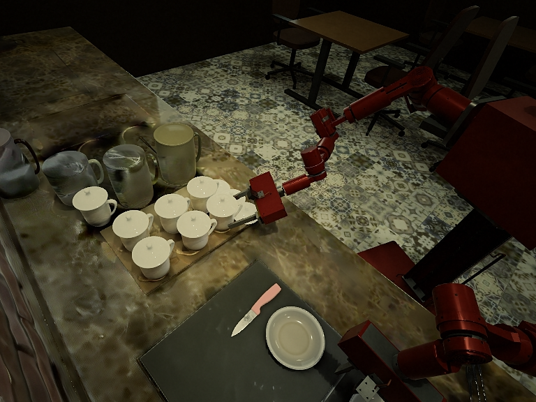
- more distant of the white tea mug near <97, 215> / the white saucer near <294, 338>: The white tea mug.
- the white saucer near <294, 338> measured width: 0.146 m.
